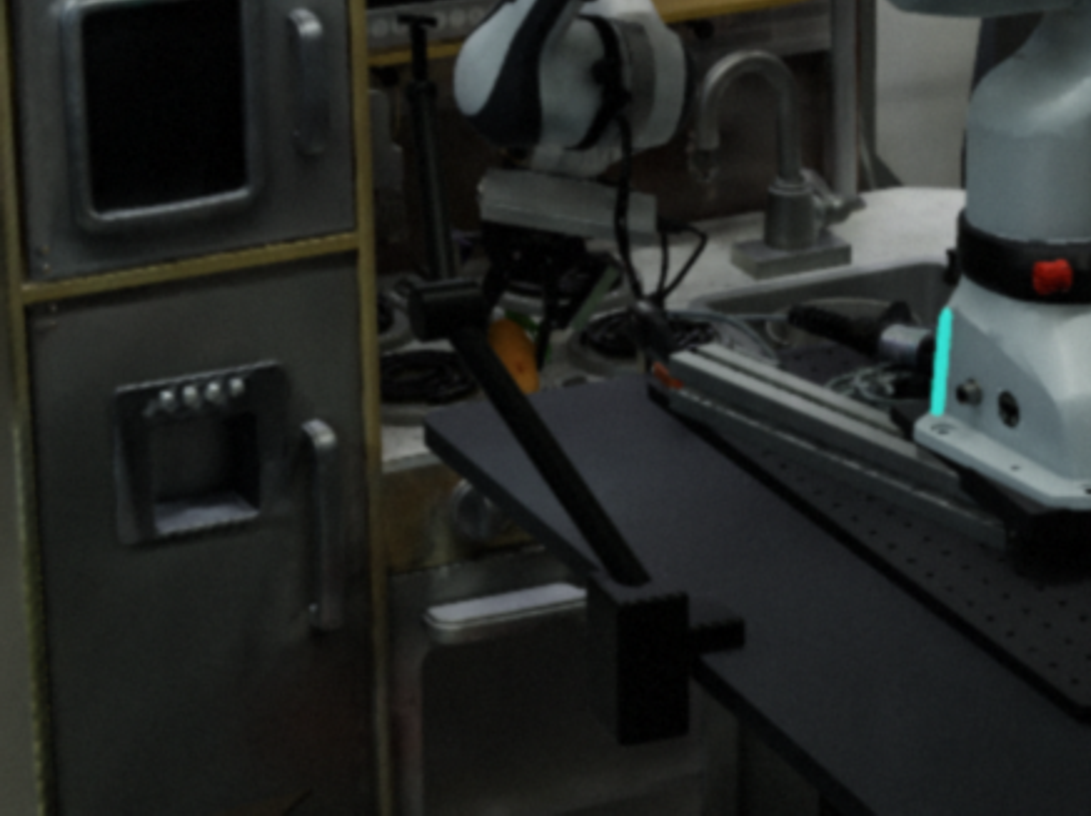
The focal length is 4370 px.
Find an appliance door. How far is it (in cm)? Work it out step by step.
Location: (215, 83)
Edge pixels: (17, 118), (346, 77)
Size in the image = √((346 - 17)² + (118 - 77)²) = 332 px
True size ≈ 24.6 cm
Distance from the camera = focal length × true size / size in the image = 4370 × 24.6 / 332 = 323.8 cm
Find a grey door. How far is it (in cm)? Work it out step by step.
Location: (153, 627)
Edge pixels: (37, 545), (366, 532)
Size in the image = √((366 - 37)² + (545 - 532)²) = 329 px
True size ≈ 25.8 cm
Distance from the camera = focal length × true size / size in the image = 4370 × 25.8 / 329 = 342.7 cm
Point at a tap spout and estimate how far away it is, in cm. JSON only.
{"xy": [787, 101], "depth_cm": 366.7}
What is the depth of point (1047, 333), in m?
2.728
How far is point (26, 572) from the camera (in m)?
3.190
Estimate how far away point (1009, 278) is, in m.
2.738
